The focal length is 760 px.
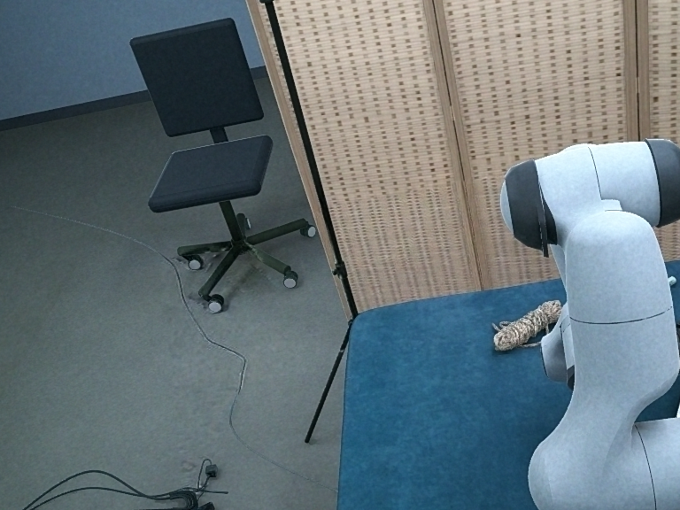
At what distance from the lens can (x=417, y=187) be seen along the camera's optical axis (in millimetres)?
2261

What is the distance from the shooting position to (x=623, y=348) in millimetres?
783

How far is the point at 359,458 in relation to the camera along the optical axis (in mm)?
1417

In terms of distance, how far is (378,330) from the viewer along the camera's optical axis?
1.702 meters

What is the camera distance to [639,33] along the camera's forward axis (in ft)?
6.226

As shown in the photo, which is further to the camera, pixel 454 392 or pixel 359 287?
pixel 359 287

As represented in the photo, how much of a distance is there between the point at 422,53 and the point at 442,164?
13.27 inches

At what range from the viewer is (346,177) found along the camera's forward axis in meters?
2.285

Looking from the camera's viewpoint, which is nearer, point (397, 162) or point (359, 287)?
point (397, 162)

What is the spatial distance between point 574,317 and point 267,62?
1.472 meters

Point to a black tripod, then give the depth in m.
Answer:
(311, 158), 1.982 m

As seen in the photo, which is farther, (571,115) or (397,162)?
(397,162)

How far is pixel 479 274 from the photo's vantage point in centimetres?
240.9

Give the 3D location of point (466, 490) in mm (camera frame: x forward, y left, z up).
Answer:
(1299, -217, -405)

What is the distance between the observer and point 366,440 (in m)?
1.448

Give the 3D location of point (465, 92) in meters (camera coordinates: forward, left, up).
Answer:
(2.077, -0.344, 0.446)

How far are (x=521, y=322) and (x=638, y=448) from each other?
0.733 m

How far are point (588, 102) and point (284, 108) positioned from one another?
0.839 metres
